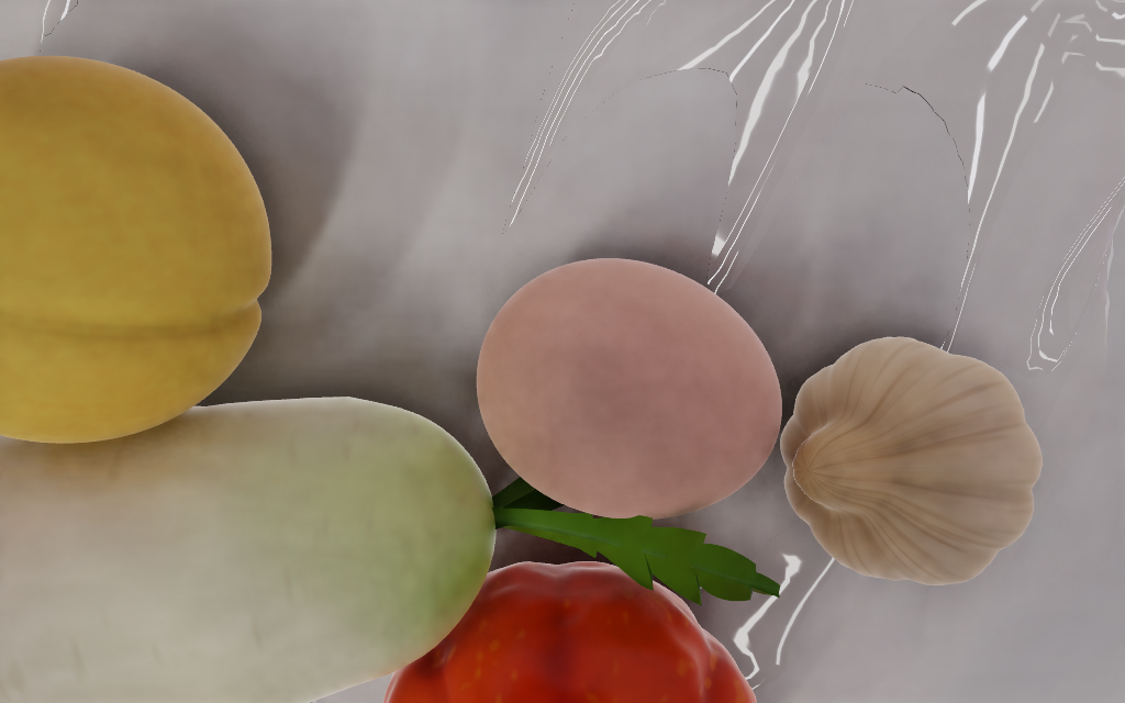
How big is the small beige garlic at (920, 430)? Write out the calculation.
Actual span ≈ 4.3 cm
Edge pixels: (874, 576), (946, 351)
Span in the image = √((946 - 874)² + (576 - 351)²) = 236 px
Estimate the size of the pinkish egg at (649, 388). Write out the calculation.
Actual span ≈ 5.2 cm
Edge pixels: (476, 388), (779, 388)
Span in the image = 779 - 476 = 303 px
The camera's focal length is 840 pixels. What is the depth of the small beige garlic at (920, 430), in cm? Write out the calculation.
Distance = focal length · actual span / span in the image = 840 · 4.3 / 236 = 15.3 cm
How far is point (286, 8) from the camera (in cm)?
15.5
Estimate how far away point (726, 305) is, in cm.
14.7
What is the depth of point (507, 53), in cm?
15.8
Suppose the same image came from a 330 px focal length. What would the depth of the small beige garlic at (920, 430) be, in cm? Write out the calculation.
Distance = focal length · actual span / span in the image = 330 · 4.3 / 236 = 6.0 cm
